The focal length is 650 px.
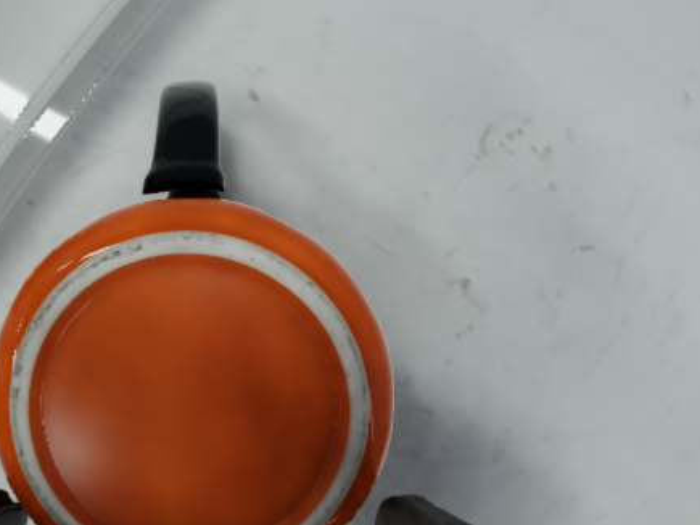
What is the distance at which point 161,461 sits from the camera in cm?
11.7

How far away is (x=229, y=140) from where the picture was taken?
204 millimetres

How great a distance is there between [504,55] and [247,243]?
0.148 meters

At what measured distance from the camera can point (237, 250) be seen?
117mm

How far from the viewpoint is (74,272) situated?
4.39 inches

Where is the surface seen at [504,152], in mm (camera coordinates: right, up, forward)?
(54, 39, 223)

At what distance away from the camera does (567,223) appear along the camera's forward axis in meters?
0.228

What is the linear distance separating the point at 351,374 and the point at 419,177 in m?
0.109

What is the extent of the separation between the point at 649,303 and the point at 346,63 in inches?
5.60

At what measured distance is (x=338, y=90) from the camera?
0.211m

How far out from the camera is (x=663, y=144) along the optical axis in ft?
0.781

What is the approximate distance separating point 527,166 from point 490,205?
0.021 m

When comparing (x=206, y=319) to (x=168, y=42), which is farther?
(x=168, y=42)

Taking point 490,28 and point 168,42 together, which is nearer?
point 168,42

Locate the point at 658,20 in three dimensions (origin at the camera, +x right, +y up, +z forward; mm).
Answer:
(130, 102, 240)

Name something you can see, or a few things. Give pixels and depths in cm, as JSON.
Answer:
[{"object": "orange mug", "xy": [206, 385], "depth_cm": 11.9}]

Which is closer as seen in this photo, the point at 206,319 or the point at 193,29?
the point at 206,319

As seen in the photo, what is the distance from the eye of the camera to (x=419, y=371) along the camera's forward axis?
21.6 centimetres
